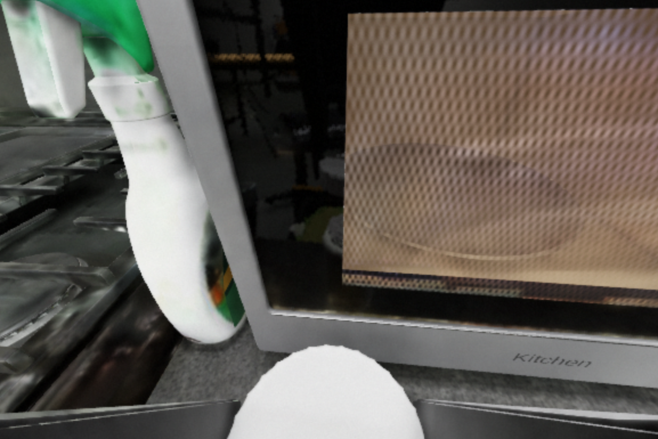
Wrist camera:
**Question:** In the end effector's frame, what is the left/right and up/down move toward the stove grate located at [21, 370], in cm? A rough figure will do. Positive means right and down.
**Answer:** [-17, 4]

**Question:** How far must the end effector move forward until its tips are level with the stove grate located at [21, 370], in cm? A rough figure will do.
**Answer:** 6

